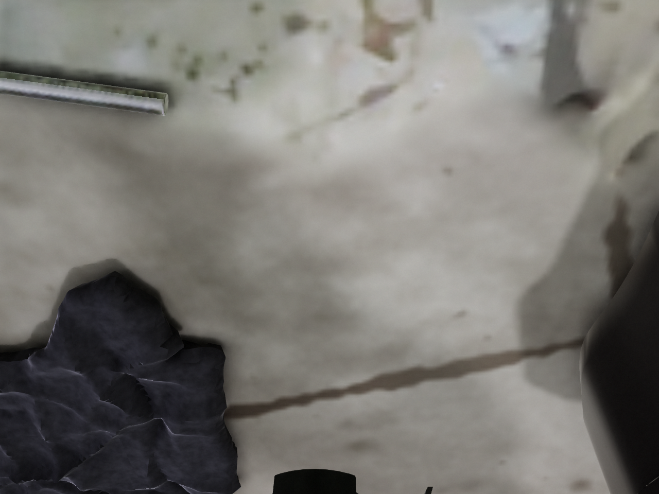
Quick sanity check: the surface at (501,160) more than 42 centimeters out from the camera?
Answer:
no
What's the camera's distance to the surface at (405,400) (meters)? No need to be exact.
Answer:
I'd say 0.31 meters.
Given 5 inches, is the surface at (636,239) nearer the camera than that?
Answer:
no
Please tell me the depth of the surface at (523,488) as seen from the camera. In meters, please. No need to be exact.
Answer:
I'd estimate 0.35 meters.
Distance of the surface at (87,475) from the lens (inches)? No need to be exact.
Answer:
The camera is 13 inches from the surface at (87,475).
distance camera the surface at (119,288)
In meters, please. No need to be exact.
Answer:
Roughly 0.26 meters from the viewpoint.
